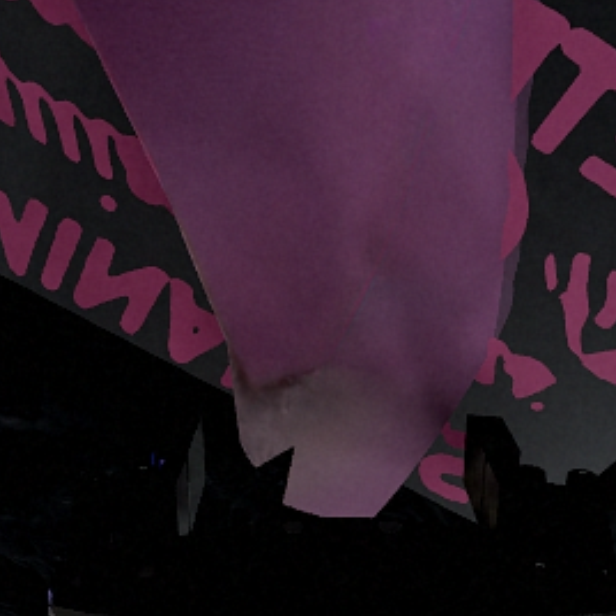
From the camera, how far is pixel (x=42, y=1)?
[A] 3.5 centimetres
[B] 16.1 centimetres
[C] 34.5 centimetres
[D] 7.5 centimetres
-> [B]
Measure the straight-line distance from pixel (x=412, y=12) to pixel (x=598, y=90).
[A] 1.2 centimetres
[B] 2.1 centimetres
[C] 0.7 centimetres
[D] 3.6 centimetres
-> [D]
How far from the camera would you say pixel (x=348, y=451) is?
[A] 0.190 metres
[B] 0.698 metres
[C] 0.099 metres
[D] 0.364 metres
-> [A]
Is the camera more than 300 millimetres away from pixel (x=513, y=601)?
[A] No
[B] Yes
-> [A]
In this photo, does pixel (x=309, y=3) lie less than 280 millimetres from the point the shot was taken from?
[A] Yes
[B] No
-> [A]
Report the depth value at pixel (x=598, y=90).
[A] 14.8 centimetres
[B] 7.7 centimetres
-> [A]
